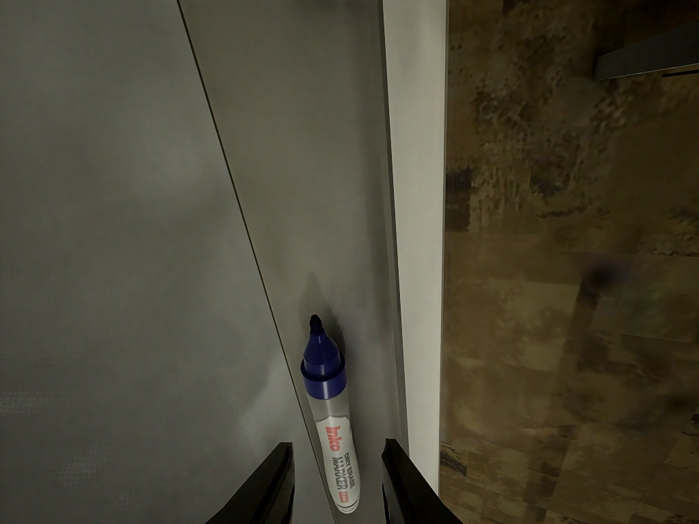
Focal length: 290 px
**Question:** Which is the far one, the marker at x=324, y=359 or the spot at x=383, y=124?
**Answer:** The more distant is the marker at x=324, y=359.

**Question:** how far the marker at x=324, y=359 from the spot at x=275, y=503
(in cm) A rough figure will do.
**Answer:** Estimated: 4 cm.

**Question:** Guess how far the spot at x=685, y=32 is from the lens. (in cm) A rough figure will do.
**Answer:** 33 cm, roughly.

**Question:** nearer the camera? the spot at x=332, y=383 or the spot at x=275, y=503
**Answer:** The spot at x=275, y=503 is in front.

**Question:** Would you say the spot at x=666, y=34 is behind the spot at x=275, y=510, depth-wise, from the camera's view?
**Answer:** yep

